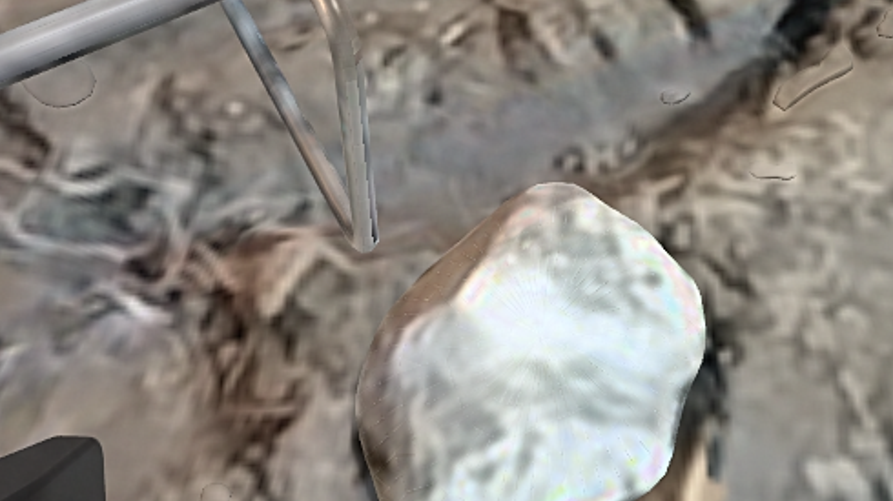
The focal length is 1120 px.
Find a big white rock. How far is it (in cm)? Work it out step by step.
Location: (487, 363)
Edge pixels: (419, 277), (632, 500)
Size in the image = √((632 - 419)² + (500 - 277)²) = 308 px
Actual size ≈ 10.3 cm
Distance from the camera = focal length · actual size / size in the image = 1120 · 10.3 / 308 = 37.5 cm
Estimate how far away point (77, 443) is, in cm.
10.1
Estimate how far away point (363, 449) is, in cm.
36.4
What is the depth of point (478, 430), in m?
0.353
